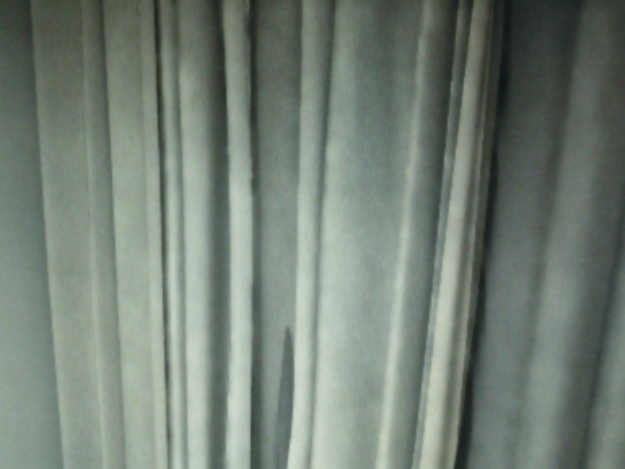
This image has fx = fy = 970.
[INFO] line length pixel (x=620, y=129) to pixel (x=334, y=233) (m): 0.6
[INFO] pixel (x=30, y=306) distance from pixel (x=339, y=145) (m): 1.2
[INFO] pixel (x=319, y=354) distance from viewpoint (m): 2.0
[INFO] camera proximity pixel (x=30, y=306) vs pixel (x=620, y=129): pixel (x=620, y=129)
